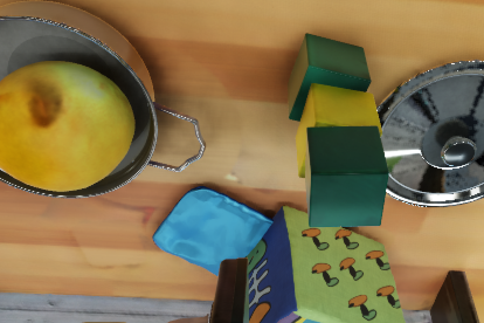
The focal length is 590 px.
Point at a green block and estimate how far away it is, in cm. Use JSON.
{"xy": [333, 183], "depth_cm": 21.9}
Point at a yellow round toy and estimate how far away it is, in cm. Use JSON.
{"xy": [30, 131], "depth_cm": 23.9}
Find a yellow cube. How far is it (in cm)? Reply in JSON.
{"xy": [357, 110], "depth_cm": 24.8}
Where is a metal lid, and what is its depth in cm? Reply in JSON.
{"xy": [436, 131], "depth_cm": 31.0}
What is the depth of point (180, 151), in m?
0.321
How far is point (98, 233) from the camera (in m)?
0.364
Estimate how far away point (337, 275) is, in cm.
32.1
